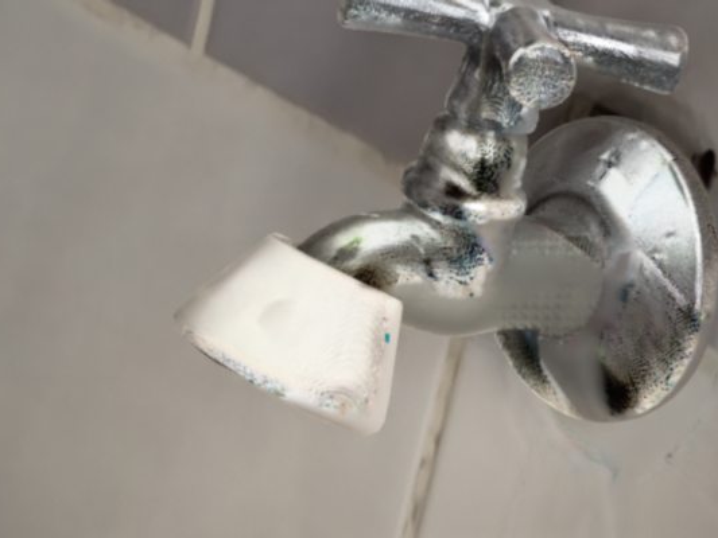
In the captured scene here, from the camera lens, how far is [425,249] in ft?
1.634

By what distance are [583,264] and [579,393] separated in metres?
0.028

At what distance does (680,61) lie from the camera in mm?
500

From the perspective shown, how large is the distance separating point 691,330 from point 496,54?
0.224 feet

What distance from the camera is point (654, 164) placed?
528mm

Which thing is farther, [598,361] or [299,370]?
[598,361]

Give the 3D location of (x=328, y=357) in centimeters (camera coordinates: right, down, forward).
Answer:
(-0.5, 1.5, 48.0)

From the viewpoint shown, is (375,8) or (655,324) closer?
(375,8)

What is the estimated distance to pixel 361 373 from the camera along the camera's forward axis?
0.483 m

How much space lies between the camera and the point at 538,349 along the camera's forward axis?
540 millimetres

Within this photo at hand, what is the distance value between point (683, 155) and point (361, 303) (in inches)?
3.19

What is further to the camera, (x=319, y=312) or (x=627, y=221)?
(x=627, y=221)

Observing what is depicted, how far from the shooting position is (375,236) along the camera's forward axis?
49.4 cm

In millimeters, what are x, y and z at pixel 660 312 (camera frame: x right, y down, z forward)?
(55, 8, 524)

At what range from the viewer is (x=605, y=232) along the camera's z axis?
52.7 centimetres

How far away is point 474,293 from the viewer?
0.505 m

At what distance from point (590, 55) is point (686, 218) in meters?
0.042
